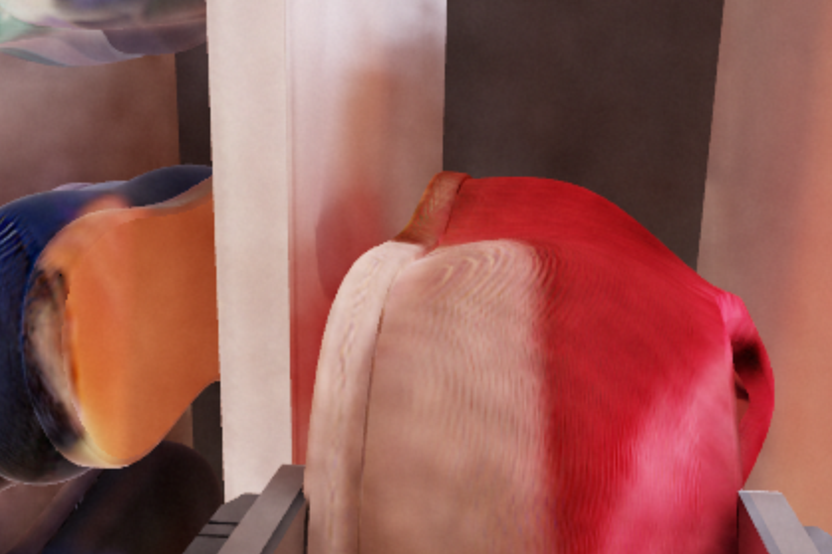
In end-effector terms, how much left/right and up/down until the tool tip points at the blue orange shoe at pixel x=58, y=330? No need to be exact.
13 centimetres left, 1 centimetre up
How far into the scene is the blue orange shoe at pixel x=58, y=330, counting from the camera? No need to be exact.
approximately 27 centimetres
